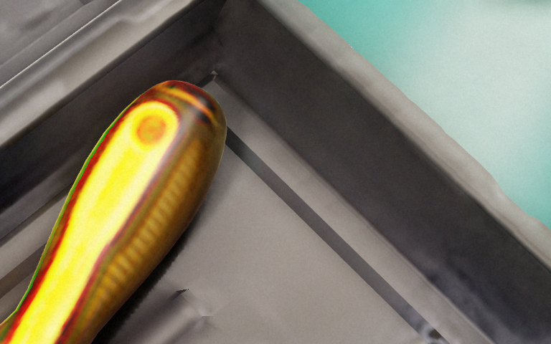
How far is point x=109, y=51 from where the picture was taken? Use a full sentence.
The range from the camera to point x=109, y=51 is 28.0 centimetres.
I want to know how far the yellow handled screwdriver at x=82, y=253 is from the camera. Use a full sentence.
The distance from the camera to the yellow handled screwdriver at x=82, y=253 comes out to 25.9 centimetres.
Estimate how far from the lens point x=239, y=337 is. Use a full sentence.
The camera is separated from point x=239, y=337 by 28.4 centimetres.
